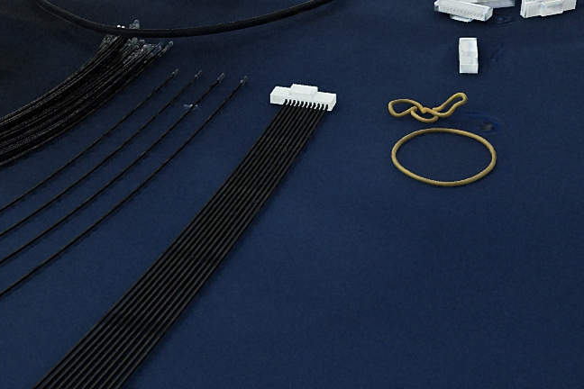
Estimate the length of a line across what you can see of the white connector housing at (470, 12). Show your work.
True span ≈ 3.0 cm
Opposite edges: (434, 5), (490, 16)
Apparent span = √((490 − 434)² + (16 − 5)²) = 57 px
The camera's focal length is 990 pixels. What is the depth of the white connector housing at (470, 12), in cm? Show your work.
Depth = focal length × true span ÷ apparent span = 990 × 3.0 ÷ 57 = 52.1 cm
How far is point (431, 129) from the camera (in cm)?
42.7
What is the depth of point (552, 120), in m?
0.430
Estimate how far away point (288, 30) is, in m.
0.522
